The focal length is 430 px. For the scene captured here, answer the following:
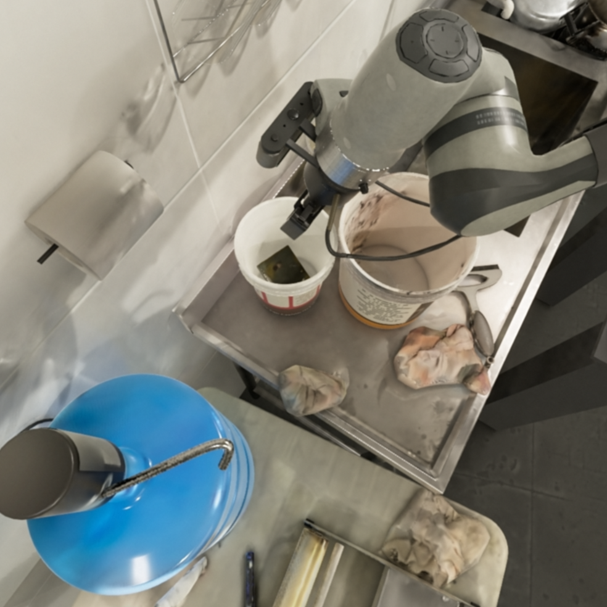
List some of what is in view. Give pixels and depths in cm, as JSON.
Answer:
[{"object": "blue water jug", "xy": [148, 504], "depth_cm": 51.3}, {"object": "beige rag", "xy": [452, 540], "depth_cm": 81.5}, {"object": "paper towel roll", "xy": [95, 242], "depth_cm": 39.6}, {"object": "grey squeegee", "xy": [477, 319], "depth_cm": 86.9}, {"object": "flat grey metal plate", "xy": [392, 597], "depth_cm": 72.8}, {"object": "pink stained rag", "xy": [432, 351], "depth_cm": 81.5}]

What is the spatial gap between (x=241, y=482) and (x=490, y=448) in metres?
1.289

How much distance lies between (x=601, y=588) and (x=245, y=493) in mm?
1472

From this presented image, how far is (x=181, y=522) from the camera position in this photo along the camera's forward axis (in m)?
0.512

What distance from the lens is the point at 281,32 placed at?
2.072 ft

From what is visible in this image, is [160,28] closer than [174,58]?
Yes

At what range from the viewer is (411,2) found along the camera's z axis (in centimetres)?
105.0

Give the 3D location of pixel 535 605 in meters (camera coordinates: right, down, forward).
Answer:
(0.782, 1.017, 1.434)

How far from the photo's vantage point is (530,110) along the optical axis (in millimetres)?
1329

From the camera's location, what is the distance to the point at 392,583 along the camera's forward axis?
73.6 centimetres

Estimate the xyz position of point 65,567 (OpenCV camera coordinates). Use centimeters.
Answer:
(-27.9, 30.9, 49.9)

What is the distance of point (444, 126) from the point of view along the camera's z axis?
1.328ft

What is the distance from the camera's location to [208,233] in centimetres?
75.7

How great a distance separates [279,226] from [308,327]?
0.708ft

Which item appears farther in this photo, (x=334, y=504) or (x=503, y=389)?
(x=503, y=389)

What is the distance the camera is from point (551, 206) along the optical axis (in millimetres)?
1006

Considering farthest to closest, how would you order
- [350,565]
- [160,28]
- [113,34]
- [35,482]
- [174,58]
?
[350,565] → [174,58] → [160,28] → [113,34] → [35,482]

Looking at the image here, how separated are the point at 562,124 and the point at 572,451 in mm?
1181
